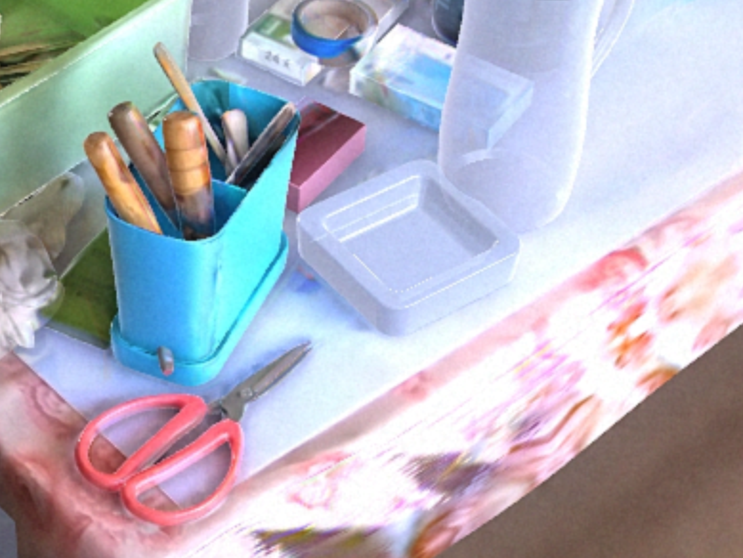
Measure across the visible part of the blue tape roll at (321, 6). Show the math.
Real size ≈ 6.7 cm
Edges: (290, 29), (377, 29)
Size in pixels = 377 − 290 = 87 px
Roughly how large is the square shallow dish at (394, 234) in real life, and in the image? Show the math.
Real size ≈ 12.8 cm
Edges: (329, 284), (485, 206)
Size in pixels = √((485 − 329)² + (284 − 206)²) = 174 px
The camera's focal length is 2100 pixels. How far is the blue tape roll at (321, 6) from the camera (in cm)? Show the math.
Depth = focal length × real size ÷ size in pixels = 2100 × 6.7 ÷ 87 = 161.7 cm
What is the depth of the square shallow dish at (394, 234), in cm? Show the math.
Depth = focal length × real size ÷ size in pixels = 2100 × 12.8 ÷ 174 = 154.5 cm
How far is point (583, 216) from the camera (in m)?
1.561
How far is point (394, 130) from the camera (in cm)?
160.3
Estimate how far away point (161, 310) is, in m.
1.347
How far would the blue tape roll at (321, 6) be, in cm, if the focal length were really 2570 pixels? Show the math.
Depth = focal length × real size ÷ size in pixels = 2570 × 6.7 ÷ 87 = 197.9 cm
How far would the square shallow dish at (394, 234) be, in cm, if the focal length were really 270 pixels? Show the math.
Depth = focal length × real size ÷ size in pixels = 270 × 12.8 ÷ 174 = 19.9 cm
